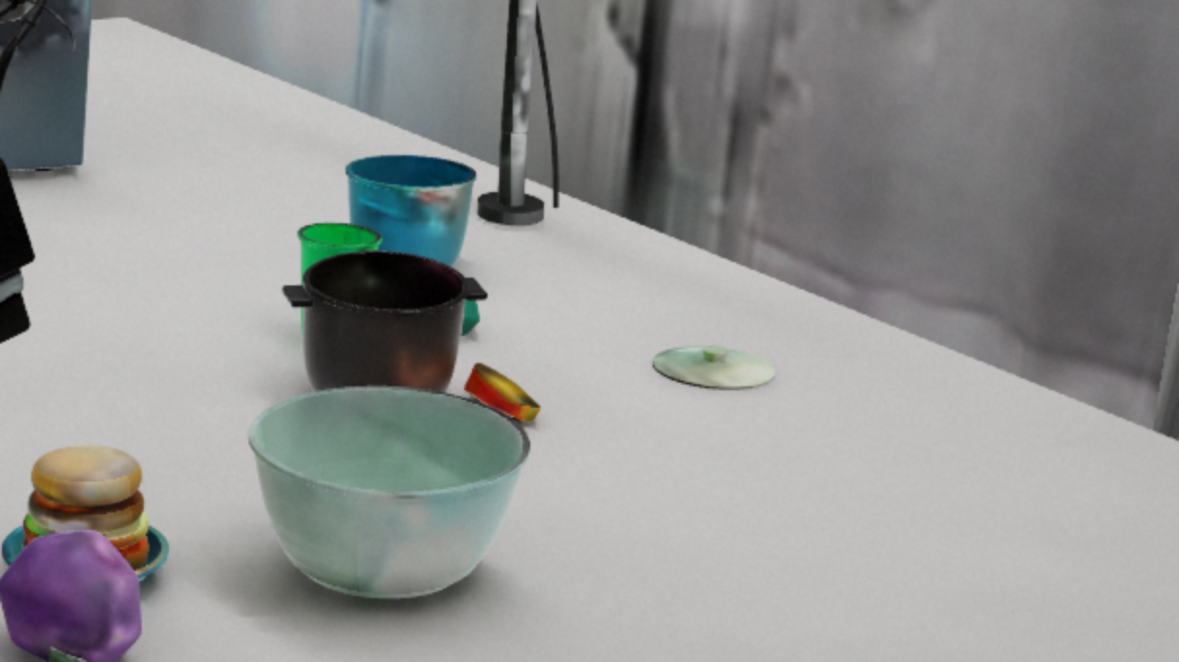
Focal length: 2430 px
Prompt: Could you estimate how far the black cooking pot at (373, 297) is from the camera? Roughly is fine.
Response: 1.8 m

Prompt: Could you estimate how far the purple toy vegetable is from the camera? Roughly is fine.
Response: 1.3 m

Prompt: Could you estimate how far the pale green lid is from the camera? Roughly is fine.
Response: 1.8 m

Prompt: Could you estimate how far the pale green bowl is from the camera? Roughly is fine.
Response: 1.3 m

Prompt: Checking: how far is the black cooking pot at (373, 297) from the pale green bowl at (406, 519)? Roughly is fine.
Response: 0.4 m

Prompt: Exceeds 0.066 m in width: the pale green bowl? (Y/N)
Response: Y

